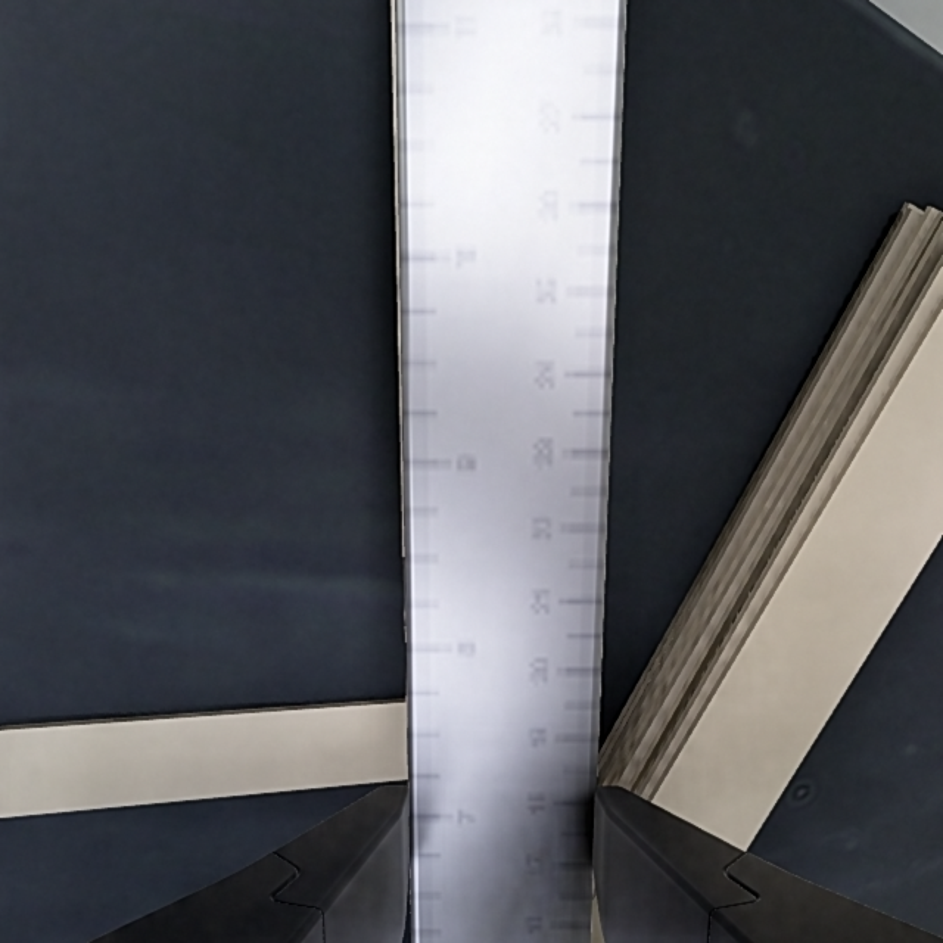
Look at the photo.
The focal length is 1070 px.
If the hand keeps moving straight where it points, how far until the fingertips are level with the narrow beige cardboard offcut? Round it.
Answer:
around 1 inch
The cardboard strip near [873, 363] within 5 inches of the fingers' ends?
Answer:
yes
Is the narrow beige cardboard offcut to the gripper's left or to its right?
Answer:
left
